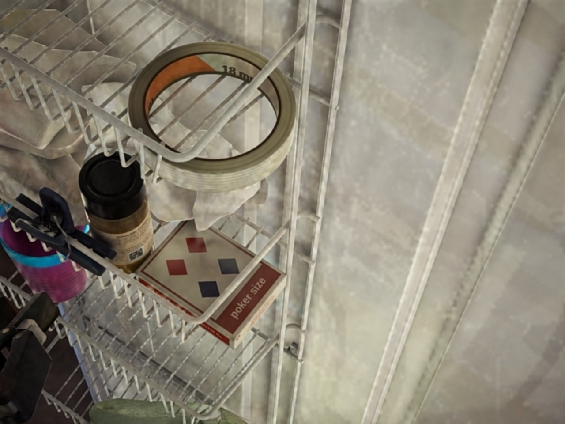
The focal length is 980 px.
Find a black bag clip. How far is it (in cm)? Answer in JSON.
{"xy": [60, 218], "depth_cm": 66.2}
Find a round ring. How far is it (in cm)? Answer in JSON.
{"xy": [176, 173], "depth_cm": 52.8}
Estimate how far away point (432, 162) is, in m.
0.569
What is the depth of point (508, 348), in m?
0.679
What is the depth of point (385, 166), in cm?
60.1
